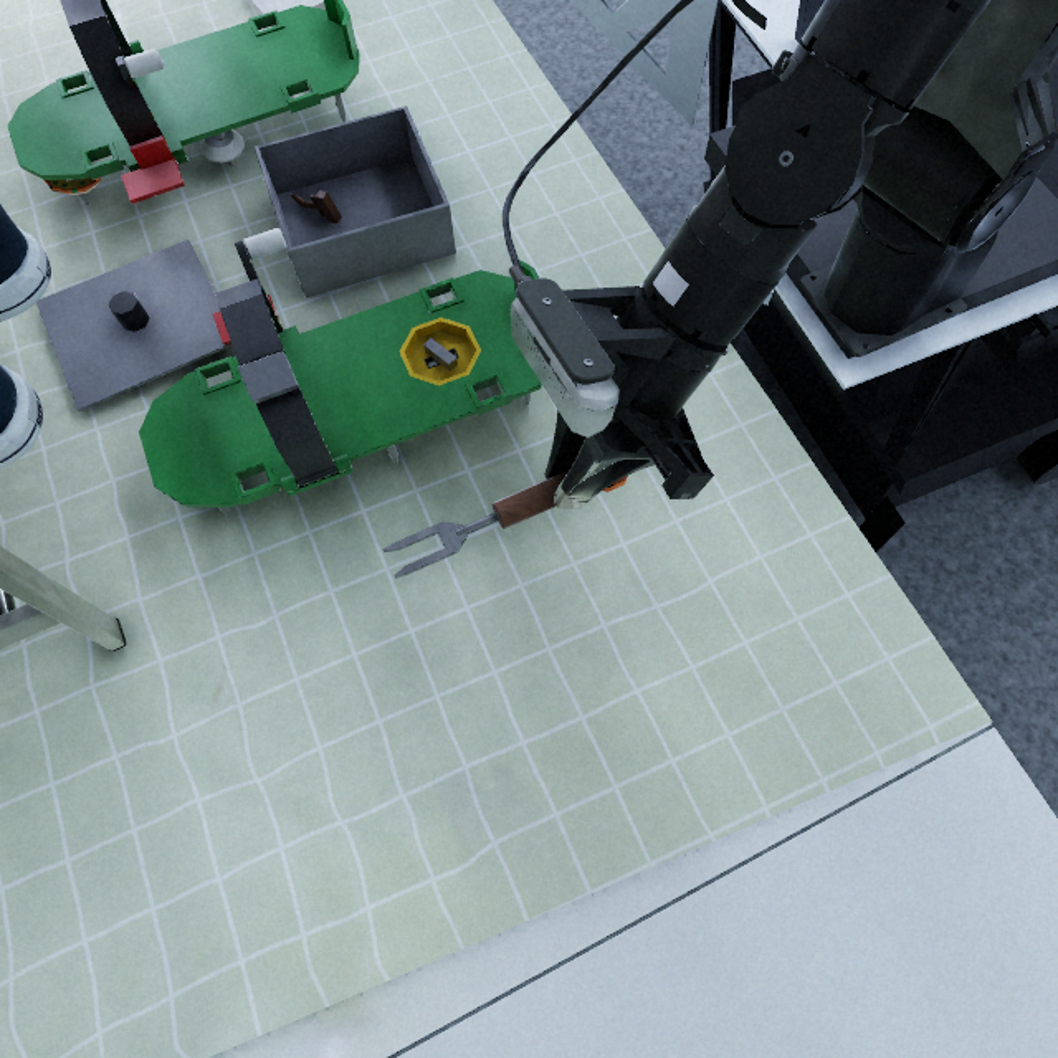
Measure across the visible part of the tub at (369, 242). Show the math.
True size ≈ 12.6 cm
Edges: (278, 223), (437, 175)
Size in the image = √((437 - 278)² + (223 - 175)²) = 166 px
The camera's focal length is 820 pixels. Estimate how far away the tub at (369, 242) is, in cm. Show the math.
Depth = focal length · true size / size in the image = 820 · 12.6 / 166 = 62.2 cm
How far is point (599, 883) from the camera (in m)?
0.48
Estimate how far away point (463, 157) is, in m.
0.70
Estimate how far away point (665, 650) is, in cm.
52.9
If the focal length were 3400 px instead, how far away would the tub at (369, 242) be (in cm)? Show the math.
Depth = focal length · true size / size in the image = 3400 · 12.6 / 166 = 258.1 cm
